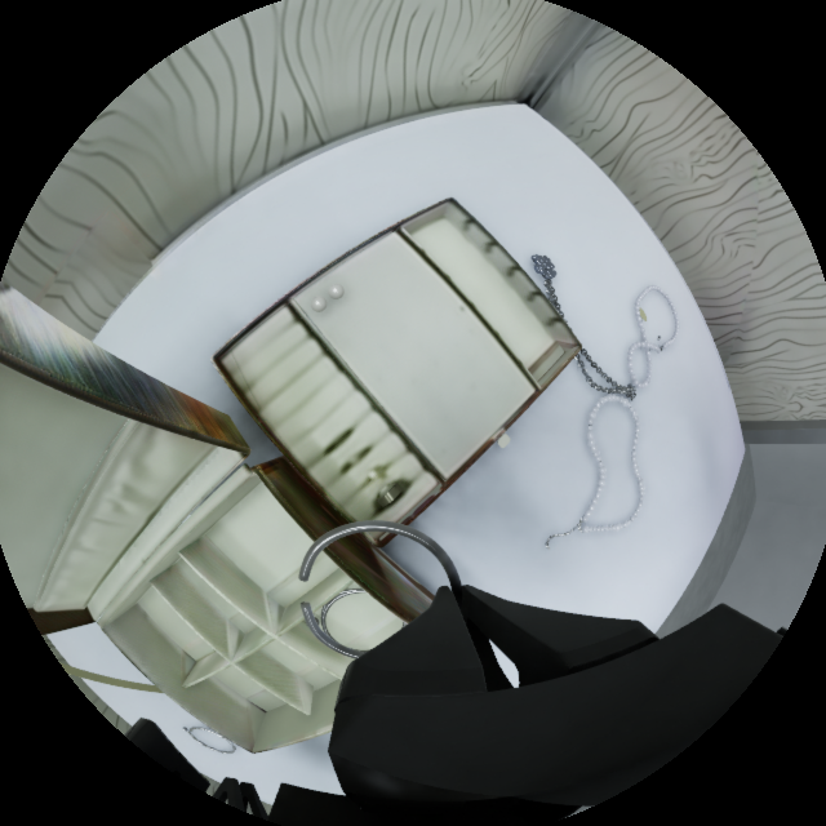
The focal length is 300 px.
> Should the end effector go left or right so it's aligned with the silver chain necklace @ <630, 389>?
right
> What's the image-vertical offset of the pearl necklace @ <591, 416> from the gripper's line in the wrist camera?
up 7.2 cm
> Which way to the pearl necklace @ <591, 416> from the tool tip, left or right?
right
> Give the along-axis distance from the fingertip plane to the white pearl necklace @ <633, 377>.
14.1 cm
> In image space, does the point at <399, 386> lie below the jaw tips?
no
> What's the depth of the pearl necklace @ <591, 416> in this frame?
23.0 cm
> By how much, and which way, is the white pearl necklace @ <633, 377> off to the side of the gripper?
right 20.6 cm
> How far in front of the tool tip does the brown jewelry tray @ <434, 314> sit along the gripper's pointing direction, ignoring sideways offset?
8.5 cm
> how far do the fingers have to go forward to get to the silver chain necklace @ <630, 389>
14.0 cm
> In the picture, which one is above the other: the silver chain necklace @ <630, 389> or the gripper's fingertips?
the silver chain necklace @ <630, 389>
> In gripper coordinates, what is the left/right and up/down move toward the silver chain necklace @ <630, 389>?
right 20.0 cm; up 9.9 cm
